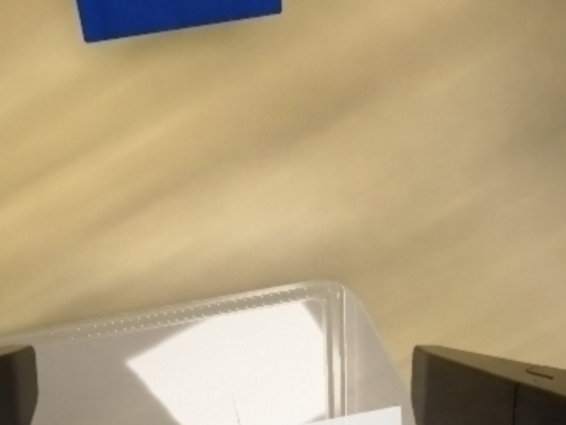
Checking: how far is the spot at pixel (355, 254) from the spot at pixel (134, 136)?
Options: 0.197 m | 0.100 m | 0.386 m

0.100 m

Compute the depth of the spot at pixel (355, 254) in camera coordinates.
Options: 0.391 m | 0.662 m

0.391 m

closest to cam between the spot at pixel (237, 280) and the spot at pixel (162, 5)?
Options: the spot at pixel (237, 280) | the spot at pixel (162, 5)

the spot at pixel (162, 5)

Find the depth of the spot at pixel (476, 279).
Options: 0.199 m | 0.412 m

0.412 m

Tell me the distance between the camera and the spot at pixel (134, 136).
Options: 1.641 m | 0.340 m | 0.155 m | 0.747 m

0.340 m

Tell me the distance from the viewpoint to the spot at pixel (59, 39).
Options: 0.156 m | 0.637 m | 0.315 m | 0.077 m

0.315 m

